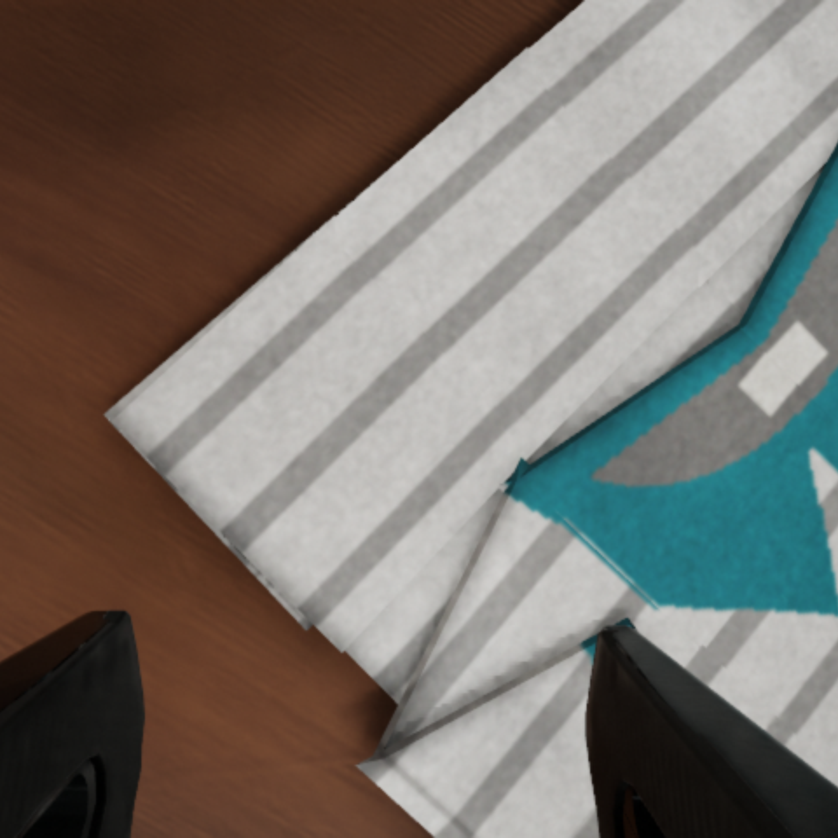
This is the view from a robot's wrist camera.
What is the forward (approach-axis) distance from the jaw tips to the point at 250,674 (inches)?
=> 3.9 inches
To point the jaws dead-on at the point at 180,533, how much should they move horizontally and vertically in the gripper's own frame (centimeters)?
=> 4.9 centimeters to the left, 5.7 centimeters down
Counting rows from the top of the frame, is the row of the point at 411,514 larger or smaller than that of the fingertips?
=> smaller
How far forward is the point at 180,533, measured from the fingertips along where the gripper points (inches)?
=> 4.5 inches
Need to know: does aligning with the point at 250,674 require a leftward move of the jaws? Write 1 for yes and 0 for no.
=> 1
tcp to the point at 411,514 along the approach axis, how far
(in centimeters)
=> 11.5 centimeters
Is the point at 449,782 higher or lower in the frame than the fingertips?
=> lower
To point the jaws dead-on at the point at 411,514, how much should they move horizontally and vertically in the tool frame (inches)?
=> 0.3 inches to the right, 2.1 inches down
